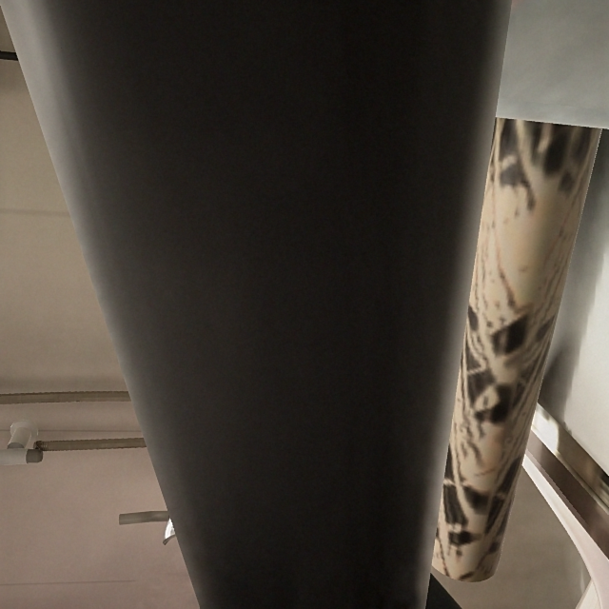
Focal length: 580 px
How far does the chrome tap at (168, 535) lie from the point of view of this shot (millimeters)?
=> around 758 mm
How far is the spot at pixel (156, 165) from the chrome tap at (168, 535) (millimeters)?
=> around 812 mm
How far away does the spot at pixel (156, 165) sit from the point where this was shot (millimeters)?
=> around 25 mm
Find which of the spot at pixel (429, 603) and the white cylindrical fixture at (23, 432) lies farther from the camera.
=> the white cylindrical fixture at (23, 432)
